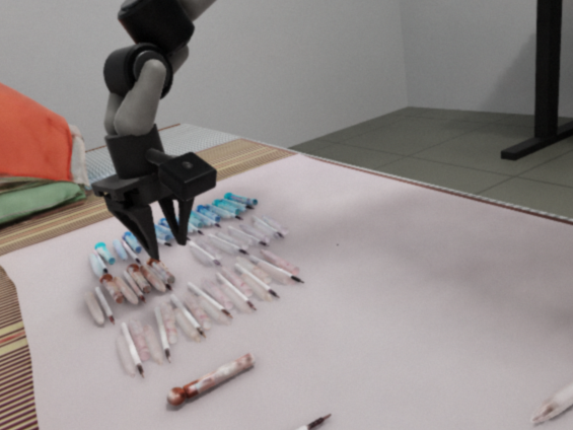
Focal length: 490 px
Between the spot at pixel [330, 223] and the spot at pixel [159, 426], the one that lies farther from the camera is the spot at pixel [330, 223].
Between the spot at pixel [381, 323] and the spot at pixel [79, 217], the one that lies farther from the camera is the spot at pixel [79, 217].
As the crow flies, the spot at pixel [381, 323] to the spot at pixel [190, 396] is 18.6 centimeters.
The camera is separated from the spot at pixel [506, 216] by 61.0 centimeters.
